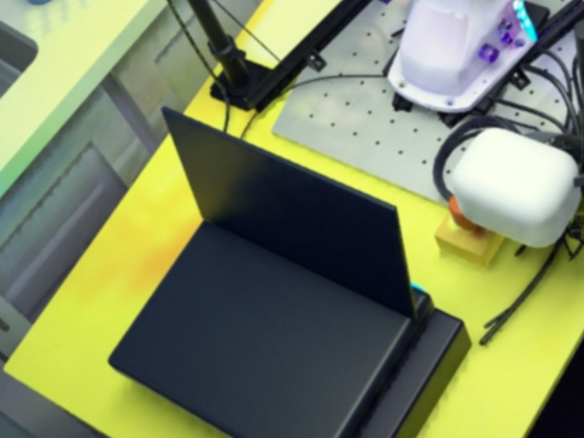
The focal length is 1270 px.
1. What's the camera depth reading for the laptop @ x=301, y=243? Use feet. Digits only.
5.3
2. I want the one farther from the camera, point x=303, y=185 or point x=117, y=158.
point x=117, y=158
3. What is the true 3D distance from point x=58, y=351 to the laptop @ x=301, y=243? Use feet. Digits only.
1.5
